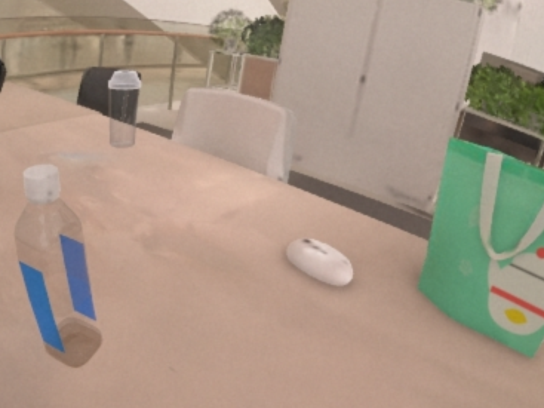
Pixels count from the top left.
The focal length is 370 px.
(1) What is the maximum extent of the white computer mouse?
1. 11.4 centimetres
2. 5.3 centimetres
3. 24.7 centimetres
Solution: 1
(2) Tell me how far into the scene the tall clear drink bottle at (125,128) sits, measured from the camera.
1. 90.0 centimetres
2. 137.9 centimetres
3. 211.4 centimetres
4. 58.7 centimetres
Solution: 1
(3) how far is the green tote bag at (500,275) from the white computer mouse at (316,255) in real life
1. 27.9 centimetres
2. 14.0 centimetres
3. 9.9 centimetres
4. 19.7 centimetres
Solution: 1
(4) Is the green tote bag nearer the camera than the white computer mouse, or is it the reverse?
1. the white computer mouse
2. the green tote bag
Solution: 2
(5) Say the depth of the clear bottle at (65,251).
1. 10.4 centimetres
2. 26.9 centimetres
3. 16.8 centimetres
Solution: 2
